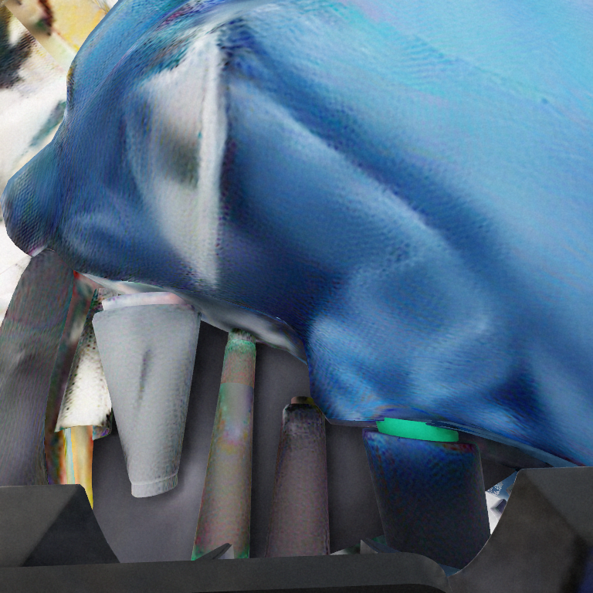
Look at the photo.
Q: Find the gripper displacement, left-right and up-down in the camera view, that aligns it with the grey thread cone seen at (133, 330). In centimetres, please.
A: 8.6 centimeters left, 4.3 centimeters up.
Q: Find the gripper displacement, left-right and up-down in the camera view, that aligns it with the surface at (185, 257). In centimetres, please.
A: 5.5 centimeters left, 8.3 centimeters up.
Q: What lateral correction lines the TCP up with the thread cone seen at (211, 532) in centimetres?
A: 4.1 centimeters left.
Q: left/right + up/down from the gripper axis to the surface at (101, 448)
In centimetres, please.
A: 11.9 centimeters left, 4.0 centimeters down.
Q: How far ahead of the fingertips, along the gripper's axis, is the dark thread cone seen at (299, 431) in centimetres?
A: 7.9 centimeters.
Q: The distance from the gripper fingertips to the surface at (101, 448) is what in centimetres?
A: 16.6 centimeters.
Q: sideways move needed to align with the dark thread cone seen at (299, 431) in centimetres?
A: 0.4 centimeters right.
